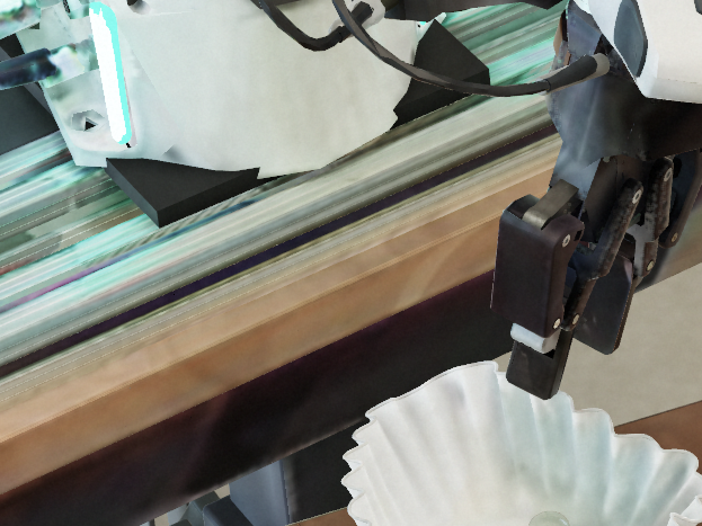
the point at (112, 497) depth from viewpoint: 7.4 ft
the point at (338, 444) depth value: 7.7 ft
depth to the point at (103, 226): 7.5 ft
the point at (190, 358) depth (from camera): 7.3 ft
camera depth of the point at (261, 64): 7.3 ft
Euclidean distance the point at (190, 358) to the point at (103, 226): 0.3 ft
